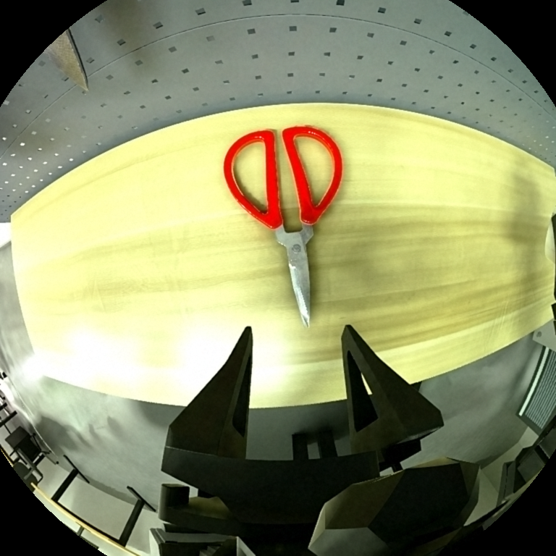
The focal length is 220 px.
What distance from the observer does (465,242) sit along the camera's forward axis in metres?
0.17

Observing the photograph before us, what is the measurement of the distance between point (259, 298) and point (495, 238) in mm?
272

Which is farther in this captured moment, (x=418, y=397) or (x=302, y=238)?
(x=302, y=238)

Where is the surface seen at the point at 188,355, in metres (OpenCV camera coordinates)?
(-0.085, 0.073, 0.193)

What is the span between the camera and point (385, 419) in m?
0.07

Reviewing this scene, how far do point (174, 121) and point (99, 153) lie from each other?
0.328ft

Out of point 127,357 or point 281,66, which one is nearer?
point 281,66

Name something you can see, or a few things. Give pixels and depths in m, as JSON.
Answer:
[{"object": "red handled scissors", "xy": [310, 211], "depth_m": 0.160}]

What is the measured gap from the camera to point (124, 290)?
18.3 centimetres

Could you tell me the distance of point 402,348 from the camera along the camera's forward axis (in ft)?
0.62

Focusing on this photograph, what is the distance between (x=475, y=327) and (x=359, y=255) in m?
0.18

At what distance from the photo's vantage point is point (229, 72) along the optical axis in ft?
0.36

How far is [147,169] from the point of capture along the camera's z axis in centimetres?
16.4

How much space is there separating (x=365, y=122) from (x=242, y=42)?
123 mm

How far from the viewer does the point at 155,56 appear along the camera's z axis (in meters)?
0.07

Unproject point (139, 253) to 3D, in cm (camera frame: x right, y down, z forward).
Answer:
(-12.6, -2.3, 17.7)

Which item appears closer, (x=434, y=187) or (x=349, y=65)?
(x=349, y=65)

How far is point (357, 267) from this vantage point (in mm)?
177
